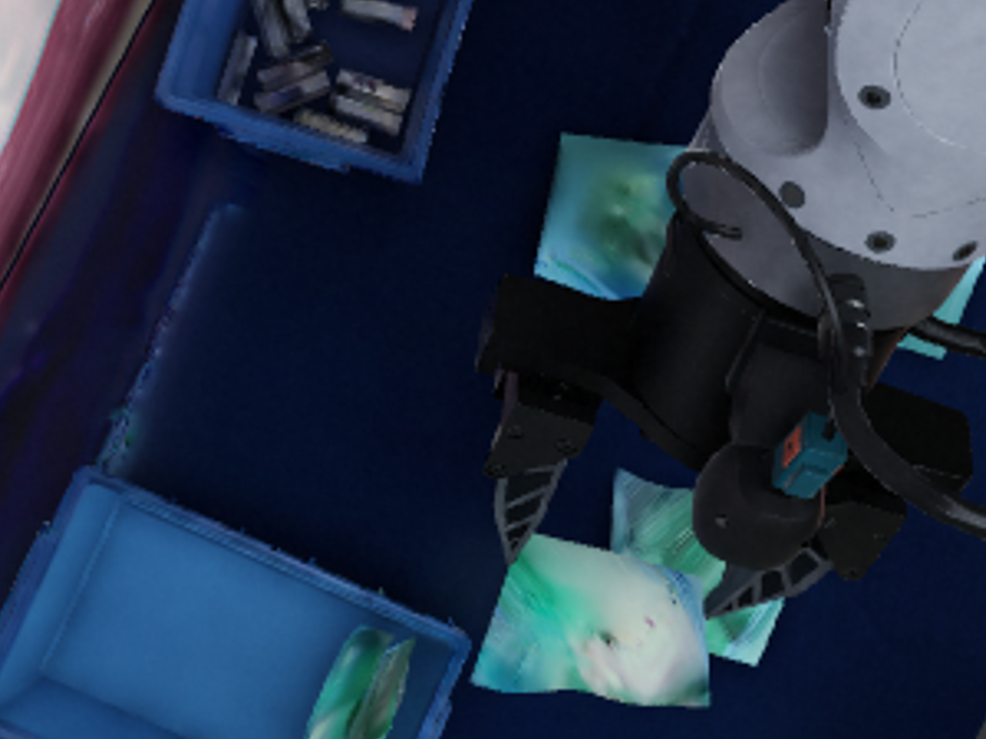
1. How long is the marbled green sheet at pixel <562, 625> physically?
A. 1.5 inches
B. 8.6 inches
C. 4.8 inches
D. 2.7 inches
D
